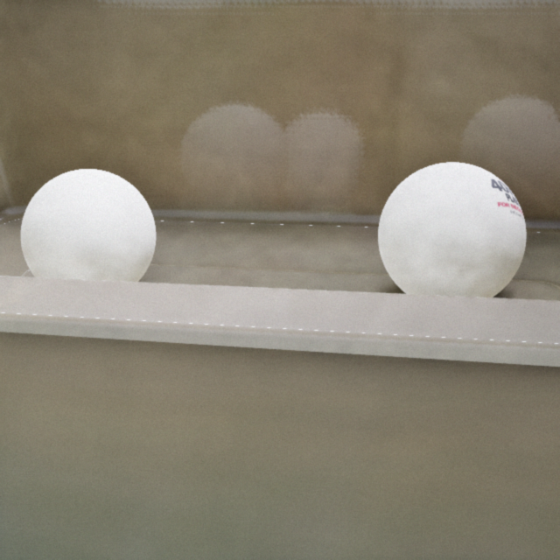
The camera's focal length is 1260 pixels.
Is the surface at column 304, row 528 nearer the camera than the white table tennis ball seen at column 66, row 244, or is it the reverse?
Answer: The closer one is the surface at column 304, row 528.
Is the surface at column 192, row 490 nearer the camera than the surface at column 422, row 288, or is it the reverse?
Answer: The closer one is the surface at column 192, row 490.
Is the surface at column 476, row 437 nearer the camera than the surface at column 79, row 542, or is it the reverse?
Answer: The closer one is the surface at column 476, row 437.
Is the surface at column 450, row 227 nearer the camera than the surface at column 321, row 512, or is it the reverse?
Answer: The closer one is the surface at column 321, row 512.
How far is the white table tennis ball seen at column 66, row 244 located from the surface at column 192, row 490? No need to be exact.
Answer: It comes to 0.13 m.
